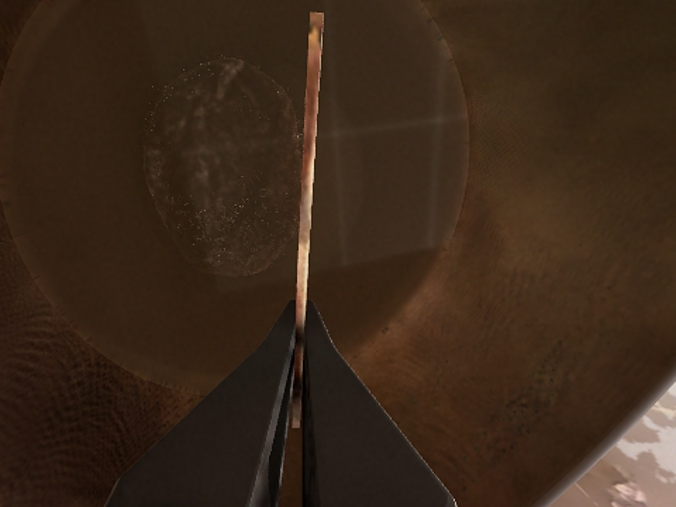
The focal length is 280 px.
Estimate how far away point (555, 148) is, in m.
0.100
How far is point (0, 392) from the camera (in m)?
0.089
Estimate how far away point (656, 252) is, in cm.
8.2
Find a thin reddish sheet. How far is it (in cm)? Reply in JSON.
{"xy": [311, 106], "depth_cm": 6.7}
